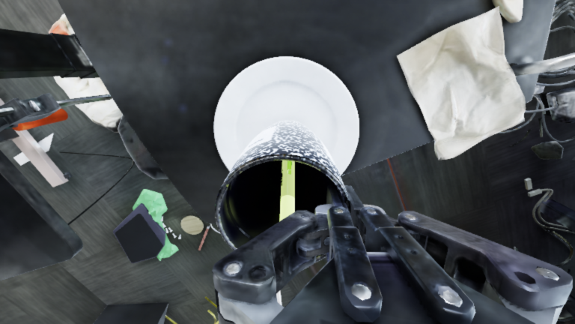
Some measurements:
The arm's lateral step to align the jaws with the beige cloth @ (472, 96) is 18.8 cm right.
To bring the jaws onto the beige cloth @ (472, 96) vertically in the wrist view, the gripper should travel 7.2 cm up.
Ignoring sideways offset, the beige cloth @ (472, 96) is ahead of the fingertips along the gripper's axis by 14.3 cm.
